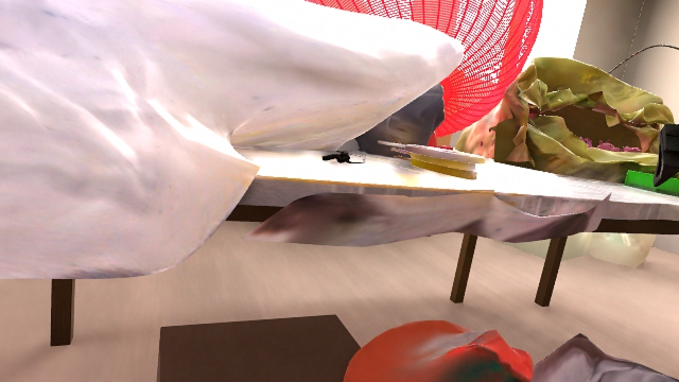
The depth of the surface at column 530, row 148 is 40 in.
The red plastic basket near column 535, row 20 appears at a camera distance of 42 in.
Along the optical axis, the surface at column 413, row 51 lies beyond the surface at column 33, row 7 by 8 in.
Between the surface at column 601, row 180 and the surface at column 0, row 207, the one lying at greater depth is the surface at column 601, row 180.
In this image, the depth of the surface at column 275, row 128 is roughly 22 in.
Seen from the camera, the surface at column 561, row 169 lies at a depth of 40 in.
The distance from the red plastic basket near column 535, row 20 to the surface at column 530, row 148 is 13 in.
